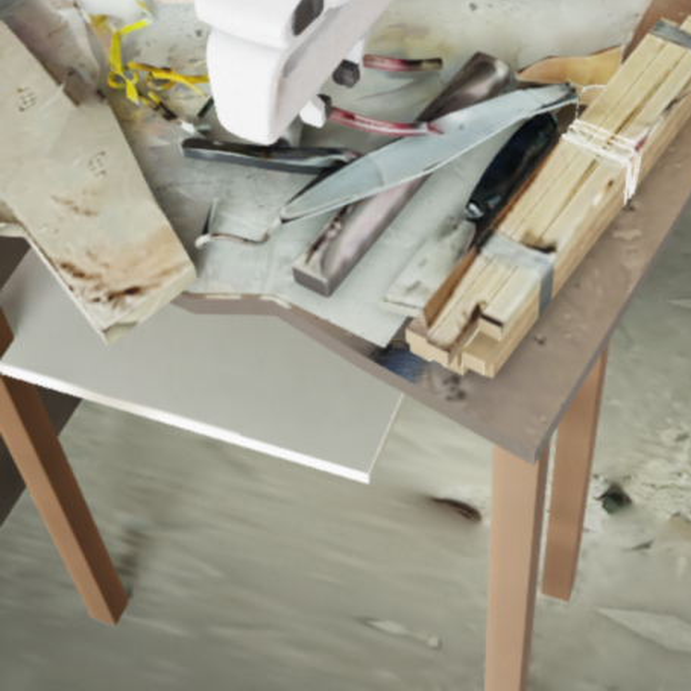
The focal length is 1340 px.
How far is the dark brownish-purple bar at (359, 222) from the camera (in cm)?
88.4
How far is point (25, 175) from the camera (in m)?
0.923
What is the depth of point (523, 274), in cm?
81.1
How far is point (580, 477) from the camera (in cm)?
143.0
